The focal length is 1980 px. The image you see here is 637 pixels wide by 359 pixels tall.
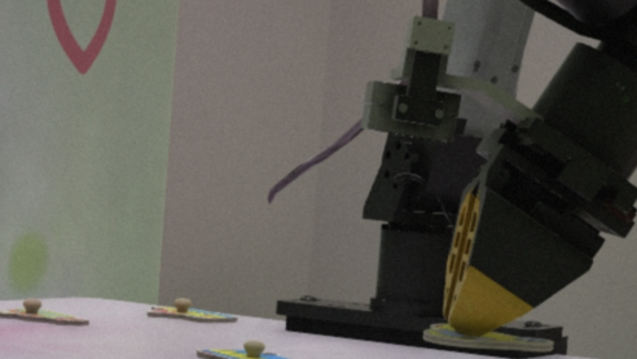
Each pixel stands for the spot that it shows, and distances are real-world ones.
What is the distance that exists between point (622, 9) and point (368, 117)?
12.7cm

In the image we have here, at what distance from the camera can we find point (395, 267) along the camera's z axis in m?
1.388

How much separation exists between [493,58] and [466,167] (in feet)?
0.256

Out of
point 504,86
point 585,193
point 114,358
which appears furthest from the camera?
point 504,86

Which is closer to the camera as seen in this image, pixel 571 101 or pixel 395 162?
pixel 571 101

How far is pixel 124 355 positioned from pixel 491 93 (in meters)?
0.353

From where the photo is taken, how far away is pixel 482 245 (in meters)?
0.903

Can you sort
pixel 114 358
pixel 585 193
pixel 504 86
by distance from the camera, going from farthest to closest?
pixel 504 86
pixel 114 358
pixel 585 193

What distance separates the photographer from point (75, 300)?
154.9cm

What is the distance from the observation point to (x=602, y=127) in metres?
0.910

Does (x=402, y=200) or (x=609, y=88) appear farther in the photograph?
(x=402, y=200)

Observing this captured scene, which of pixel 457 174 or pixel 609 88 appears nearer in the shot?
pixel 609 88

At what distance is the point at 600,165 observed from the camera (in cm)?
88.8

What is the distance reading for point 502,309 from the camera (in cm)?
90.9

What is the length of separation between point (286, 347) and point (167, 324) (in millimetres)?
133

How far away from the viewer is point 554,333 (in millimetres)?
1377

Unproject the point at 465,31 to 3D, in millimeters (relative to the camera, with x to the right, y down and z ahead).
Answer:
(100, -100, 1344)

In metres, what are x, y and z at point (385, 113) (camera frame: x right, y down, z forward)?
(0.031, -0.031, 0.919)

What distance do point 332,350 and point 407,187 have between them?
134mm

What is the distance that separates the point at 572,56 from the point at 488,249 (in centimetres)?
10.2

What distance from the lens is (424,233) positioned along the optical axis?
1381 mm

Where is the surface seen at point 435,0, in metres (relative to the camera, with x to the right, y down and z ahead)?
(0.054, -0.083, 0.916)

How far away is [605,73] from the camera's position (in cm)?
91.3
